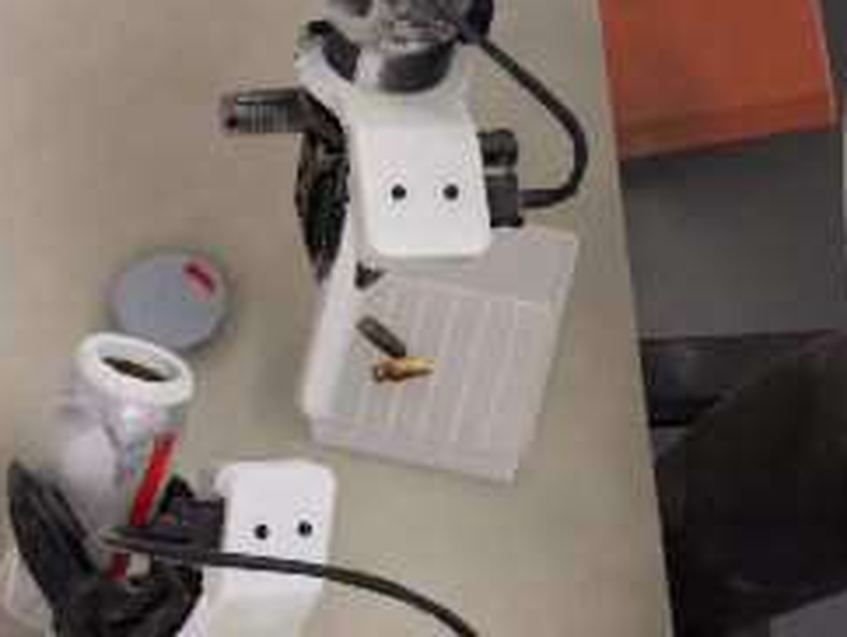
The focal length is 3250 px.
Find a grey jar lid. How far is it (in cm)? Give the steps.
Position in the image: (148, 299)
Edges: (119, 280), (227, 324)
Size in the image = sqrt((227 - 119)^2 + (324 - 280)^2) = 117 px
Physical size: about 5.1 cm
Depth = focal length * physical size / size in the image = 3250 * 5.1 / 117 = 141.7 cm
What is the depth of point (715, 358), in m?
2.159
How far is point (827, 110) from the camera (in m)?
2.407
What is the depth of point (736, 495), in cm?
154.0
